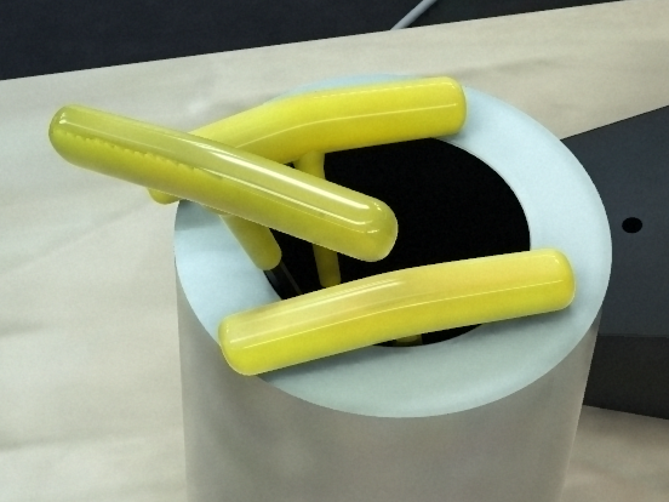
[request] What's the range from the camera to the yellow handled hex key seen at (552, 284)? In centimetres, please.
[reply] 45.5 cm
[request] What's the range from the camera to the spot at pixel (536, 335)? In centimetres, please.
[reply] 46.3 cm
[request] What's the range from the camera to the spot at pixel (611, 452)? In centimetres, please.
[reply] 63.0 cm
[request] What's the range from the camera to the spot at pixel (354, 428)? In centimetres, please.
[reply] 45.4 cm
